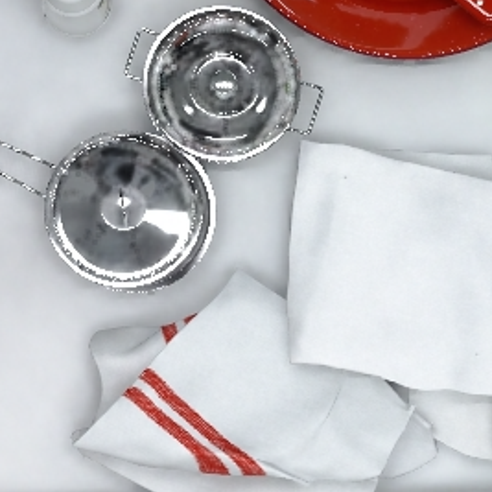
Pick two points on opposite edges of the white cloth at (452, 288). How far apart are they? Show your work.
True span ≈ 18.6 cm
Opposite edges: (439, 442), (464, 154)
Apparent span = √((464 - 439)² + (442 - 154)²) = 289 px
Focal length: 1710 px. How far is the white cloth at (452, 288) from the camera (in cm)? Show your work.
Depth = focal length × true span / apparent span = 1710 × 18.6 / 289 = 110.1 cm
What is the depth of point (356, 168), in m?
1.08
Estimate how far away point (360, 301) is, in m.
1.06
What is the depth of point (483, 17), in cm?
108.9
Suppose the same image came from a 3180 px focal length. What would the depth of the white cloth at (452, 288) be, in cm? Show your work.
Depth = focal length × true span / apparent span = 3180 × 18.6 / 289 = 204.7 cm
